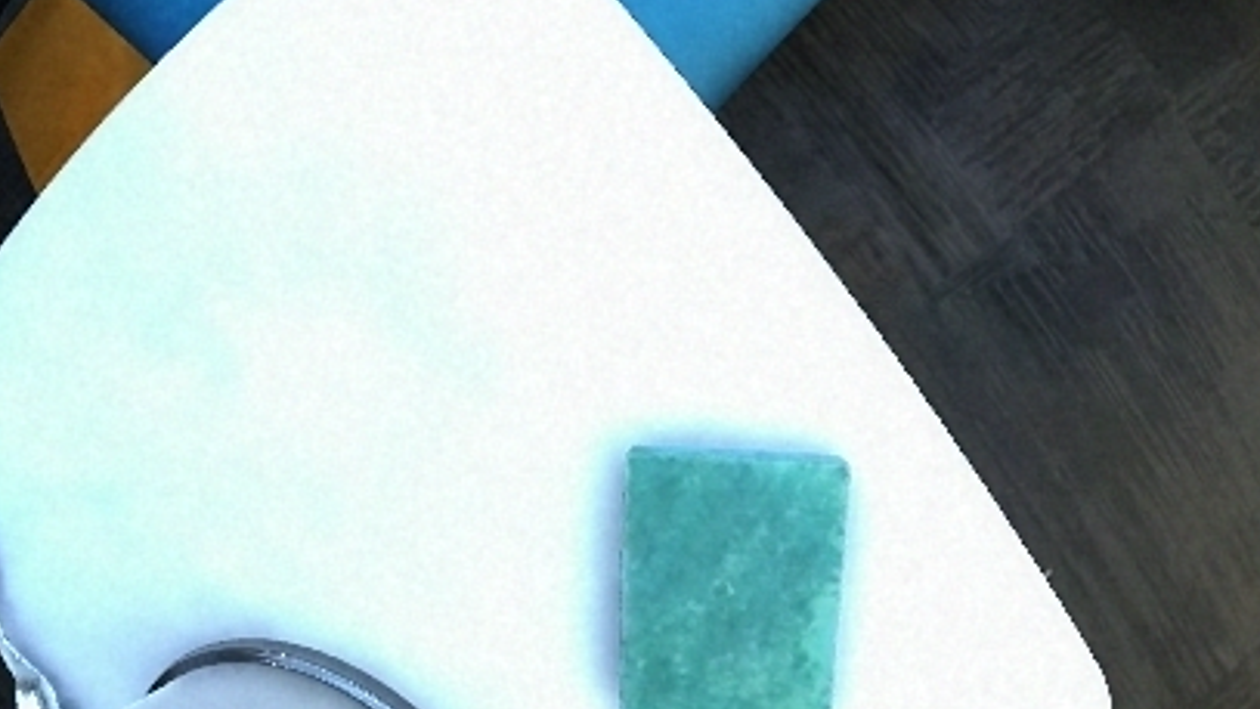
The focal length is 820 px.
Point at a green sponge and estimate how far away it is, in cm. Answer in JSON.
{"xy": [732, 592], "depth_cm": 22.2}
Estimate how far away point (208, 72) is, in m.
0.225
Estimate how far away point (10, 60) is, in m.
0.816
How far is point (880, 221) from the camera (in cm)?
83.4
